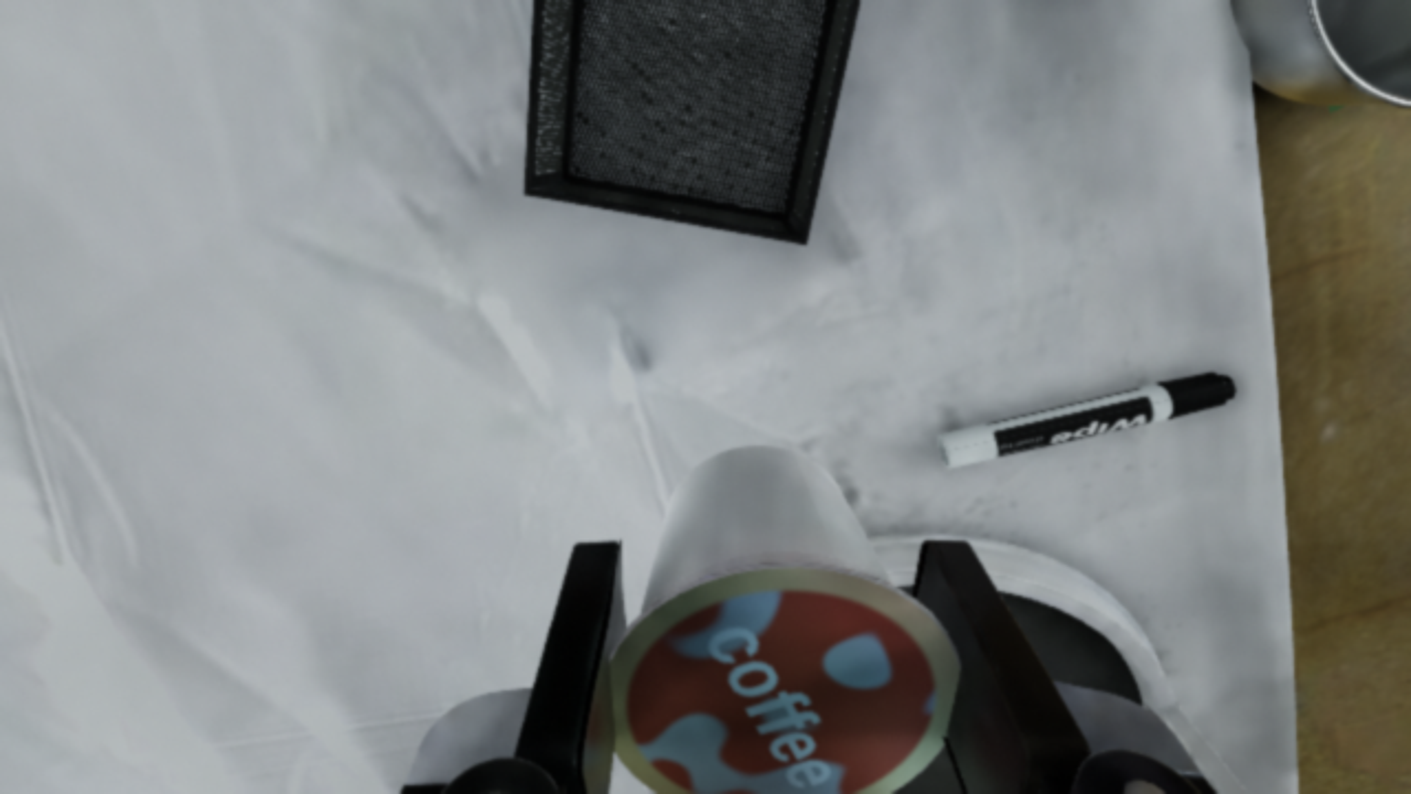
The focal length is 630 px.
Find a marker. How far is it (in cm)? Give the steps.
Location: (1094, 409)
Edge pixels: (939, 452), (1171, 399)
Size in pixels = √((1171 - 939)² + (452 - 399)²) = 238 px
True size ≈ 10.3 cm
Depth = focal length · true size / size in pixels = 630 · 10.3 / 238 = 27.3 cm
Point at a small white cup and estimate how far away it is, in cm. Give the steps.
Location: (805, 656)
Edge pixels: (634, 619), (936, 619)
Size in pixels = 936 - 634 = 302 px
True size ≈ 3.9 cm
Depth = focal length · true size / size in pixels = 630 · 3.9 / 302 = 8.1 cm
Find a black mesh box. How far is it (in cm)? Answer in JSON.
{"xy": [803, 157], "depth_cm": 25.7}
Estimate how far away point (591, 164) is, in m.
0.266
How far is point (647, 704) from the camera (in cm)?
8.7
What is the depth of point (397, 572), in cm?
35.0
